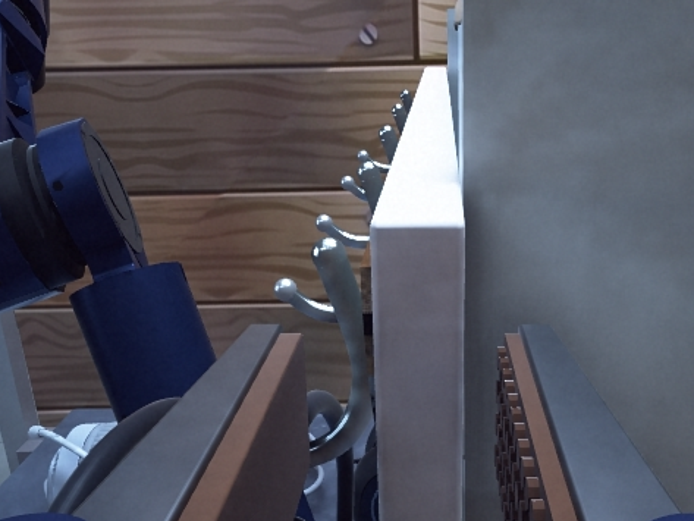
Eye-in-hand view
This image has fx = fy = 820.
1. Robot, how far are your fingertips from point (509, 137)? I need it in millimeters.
roughly 46 millimeters
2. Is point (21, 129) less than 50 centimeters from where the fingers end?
yes
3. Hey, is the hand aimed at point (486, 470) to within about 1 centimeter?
no
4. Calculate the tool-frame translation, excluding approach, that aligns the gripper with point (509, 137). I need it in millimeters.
It's 16 millimeters right and 33 millimeters up.
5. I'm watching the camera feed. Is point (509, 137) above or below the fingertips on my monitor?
Point (509, 137) appears above the fingertips in the photo.
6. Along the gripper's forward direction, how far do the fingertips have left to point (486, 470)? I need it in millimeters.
It's 31 millimeters.
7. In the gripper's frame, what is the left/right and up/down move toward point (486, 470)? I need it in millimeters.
Shift 14 millimeters right and 27 millimeters down.
